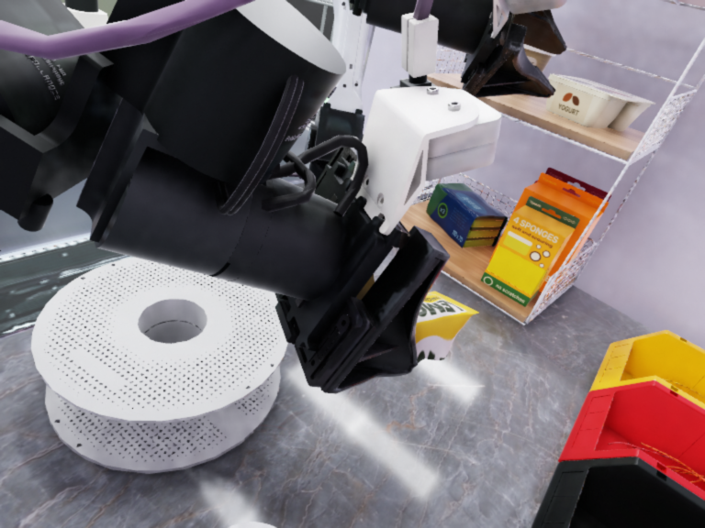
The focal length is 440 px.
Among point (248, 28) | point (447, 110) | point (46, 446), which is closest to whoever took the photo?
point (248, 28)

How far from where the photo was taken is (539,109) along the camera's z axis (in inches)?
22.82

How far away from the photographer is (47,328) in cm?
34.3

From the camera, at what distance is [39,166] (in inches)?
5.96

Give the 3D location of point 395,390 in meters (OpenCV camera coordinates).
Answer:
(0.044, 0.133, 0.459)

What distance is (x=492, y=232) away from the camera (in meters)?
0.728

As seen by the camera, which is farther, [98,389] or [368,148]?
[98,389]

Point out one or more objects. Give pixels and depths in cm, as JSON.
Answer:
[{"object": "cream container", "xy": [571, 92], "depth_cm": 54.3}, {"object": "yellow bin", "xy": [635, 353], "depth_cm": 55.1}, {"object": "white wire shelf rack", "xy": [611, 142], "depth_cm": 50.0}]

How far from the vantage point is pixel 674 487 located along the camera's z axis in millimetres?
339

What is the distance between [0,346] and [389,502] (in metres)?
0.369

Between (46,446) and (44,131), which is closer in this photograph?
(44,131)

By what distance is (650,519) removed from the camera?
35.6 cm

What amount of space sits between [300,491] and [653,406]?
358 mm

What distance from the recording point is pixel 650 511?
1.162ft

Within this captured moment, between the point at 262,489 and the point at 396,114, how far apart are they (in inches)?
11.81

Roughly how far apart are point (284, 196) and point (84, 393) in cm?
22.7

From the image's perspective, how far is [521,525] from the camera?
370 mm

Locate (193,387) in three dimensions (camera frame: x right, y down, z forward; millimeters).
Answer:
(-119, 93, 330)
